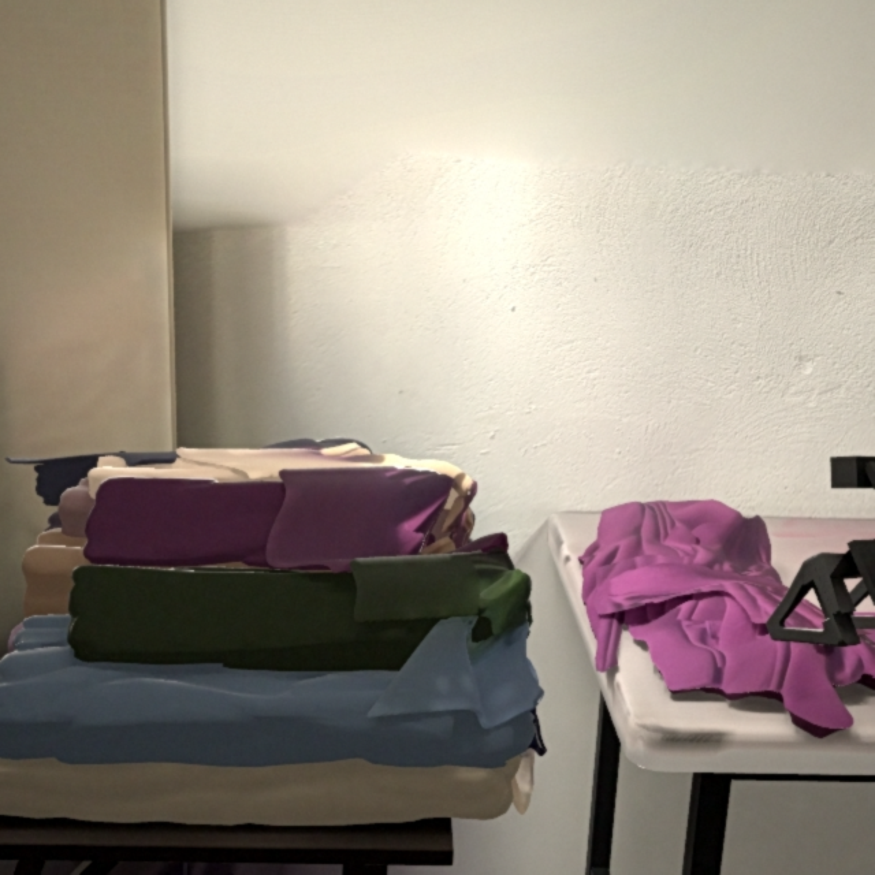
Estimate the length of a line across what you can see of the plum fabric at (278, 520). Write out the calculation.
True size ≈ 31.6 cm
Endpoints: (86, 526), (438, 516)
Size in pixels = √((438 − 86)² + (526 − 516)²) = 352 px
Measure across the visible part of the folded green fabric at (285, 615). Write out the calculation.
True size ≈ 37.9 cm
Endpoints: (68, 625), (531, 605)
Size in pixels = √((531 − 68)² + (625 − 605)²) = 463 px
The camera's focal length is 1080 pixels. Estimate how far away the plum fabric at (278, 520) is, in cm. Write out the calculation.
Distance = focal length × true size / size in pixels = 1080 × 31.6 / 352 = 97.0 cm
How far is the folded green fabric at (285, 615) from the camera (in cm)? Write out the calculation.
Distance = focal length × true size / size in pixels = 1080 × 37.9 / 463 = 88.4 cm
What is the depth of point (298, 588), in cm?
90.8
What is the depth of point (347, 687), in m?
0.850
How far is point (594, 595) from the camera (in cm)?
122.0
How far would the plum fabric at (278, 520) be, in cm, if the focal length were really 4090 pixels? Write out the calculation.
Distance = focal length × true size / size in pixels = 4090 × 31.6 / 352 = 367.2 cm
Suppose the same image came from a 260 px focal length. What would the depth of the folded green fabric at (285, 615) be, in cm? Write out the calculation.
Distance = focal length × true size / size in pixels = 260 × 37.9 / 463 = 21.3 cm
